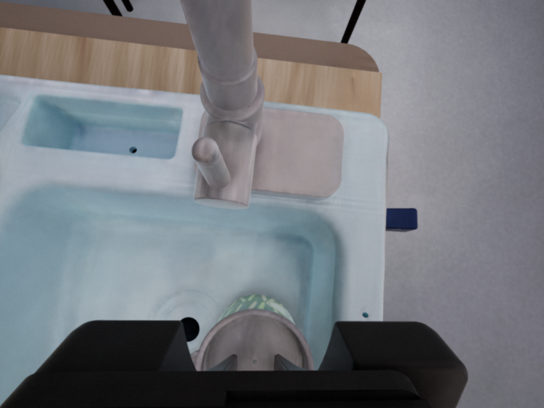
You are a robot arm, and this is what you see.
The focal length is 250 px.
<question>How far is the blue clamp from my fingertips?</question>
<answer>14.6 centimetres</answer>
